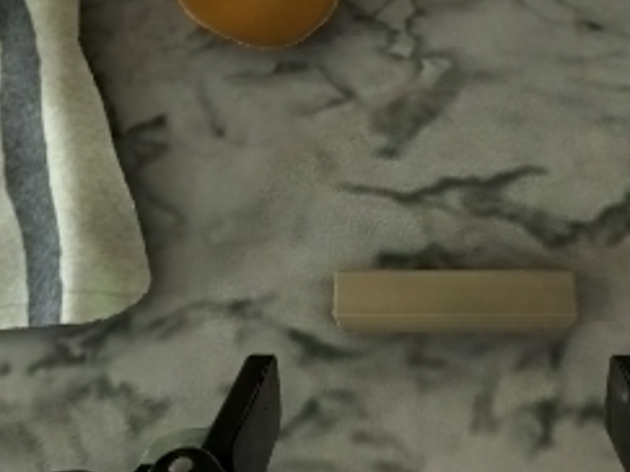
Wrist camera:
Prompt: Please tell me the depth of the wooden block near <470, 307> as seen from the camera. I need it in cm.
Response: That's 18.3 cm.

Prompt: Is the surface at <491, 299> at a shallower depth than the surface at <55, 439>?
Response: yes

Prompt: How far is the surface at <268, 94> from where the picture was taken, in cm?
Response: The surface at <268, 94> sits about 25.2 cm away.

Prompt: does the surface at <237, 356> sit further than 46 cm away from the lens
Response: no

